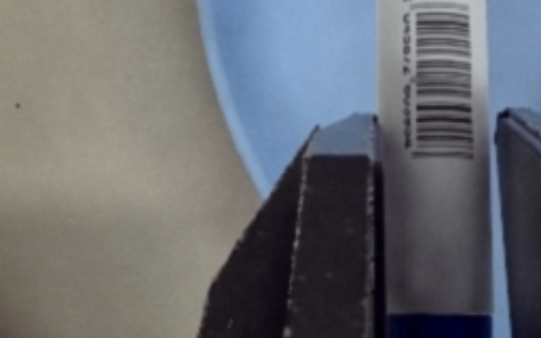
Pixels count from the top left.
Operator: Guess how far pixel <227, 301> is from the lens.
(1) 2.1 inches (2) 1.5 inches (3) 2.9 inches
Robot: (3) 2.9 inches
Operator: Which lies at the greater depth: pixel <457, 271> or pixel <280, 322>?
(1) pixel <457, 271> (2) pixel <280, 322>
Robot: (1) pixel <457, 271>
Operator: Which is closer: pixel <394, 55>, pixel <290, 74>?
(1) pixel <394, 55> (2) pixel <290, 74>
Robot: (1) pixel <394, 55>
